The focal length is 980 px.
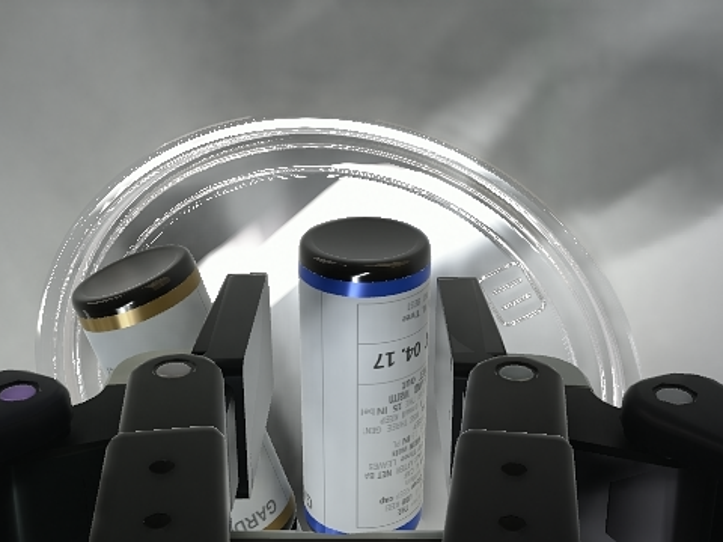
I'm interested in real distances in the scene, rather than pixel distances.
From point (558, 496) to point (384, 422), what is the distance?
0.287ft

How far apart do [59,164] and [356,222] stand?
0.061 metres

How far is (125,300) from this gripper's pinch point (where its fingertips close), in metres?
0.040

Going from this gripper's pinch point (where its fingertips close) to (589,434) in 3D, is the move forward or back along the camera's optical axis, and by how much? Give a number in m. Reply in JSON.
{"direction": "back", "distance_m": 0.051}

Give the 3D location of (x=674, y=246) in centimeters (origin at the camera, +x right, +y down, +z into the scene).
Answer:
(5.7, -0.5, 17.9)

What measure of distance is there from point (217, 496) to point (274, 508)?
10.8 cm

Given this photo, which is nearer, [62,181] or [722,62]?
[722,62]

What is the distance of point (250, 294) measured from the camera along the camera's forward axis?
0.511 ft

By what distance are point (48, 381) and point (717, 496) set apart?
0.275 feet

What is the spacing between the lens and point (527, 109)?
173 millimetres

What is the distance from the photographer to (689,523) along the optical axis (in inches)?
4.57

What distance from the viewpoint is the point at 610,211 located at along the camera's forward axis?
0.586ft

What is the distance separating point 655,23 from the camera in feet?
0.537

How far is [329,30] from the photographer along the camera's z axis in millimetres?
174

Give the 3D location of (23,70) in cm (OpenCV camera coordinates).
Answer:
(-6.4, -3.8, 18.7)

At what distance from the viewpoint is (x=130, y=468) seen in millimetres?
93

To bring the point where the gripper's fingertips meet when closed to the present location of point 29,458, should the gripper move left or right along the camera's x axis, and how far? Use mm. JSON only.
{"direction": "left", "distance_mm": 37}

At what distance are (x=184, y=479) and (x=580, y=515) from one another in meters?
0.053

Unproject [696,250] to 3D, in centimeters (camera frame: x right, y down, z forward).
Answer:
(6.1, -0.4, 17.9)

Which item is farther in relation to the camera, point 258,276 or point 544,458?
point 258,276

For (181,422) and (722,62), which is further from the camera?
(722,62)

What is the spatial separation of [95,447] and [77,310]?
0.209 feet

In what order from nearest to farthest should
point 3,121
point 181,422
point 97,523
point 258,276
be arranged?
point 97,523 < point 181,422 < point 258,276 < point 3,121

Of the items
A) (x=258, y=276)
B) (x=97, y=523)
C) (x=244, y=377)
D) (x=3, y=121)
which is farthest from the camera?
(x=3, y=121)

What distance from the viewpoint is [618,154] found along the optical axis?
0.174 m

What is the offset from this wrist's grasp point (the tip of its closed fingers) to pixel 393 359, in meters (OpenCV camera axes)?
(0.007, 0.005, 0.001)

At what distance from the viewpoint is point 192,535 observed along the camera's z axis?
8.3 cm
